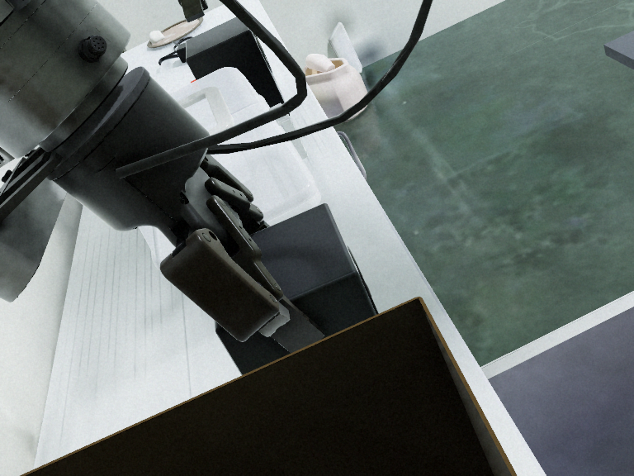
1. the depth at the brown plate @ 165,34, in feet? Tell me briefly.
Roughly 4.9 ft from the viewpoint.
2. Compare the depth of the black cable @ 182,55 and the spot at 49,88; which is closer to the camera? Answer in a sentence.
The spot at 49,88 is the nearer one.
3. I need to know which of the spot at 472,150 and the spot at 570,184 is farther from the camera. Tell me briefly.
The spot at 472,150, I'd say.
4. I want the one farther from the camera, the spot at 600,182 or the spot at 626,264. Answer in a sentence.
The spot at 600,182 sits farther back.
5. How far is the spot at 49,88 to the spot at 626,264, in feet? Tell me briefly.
Around 3.4 ft, point to point.
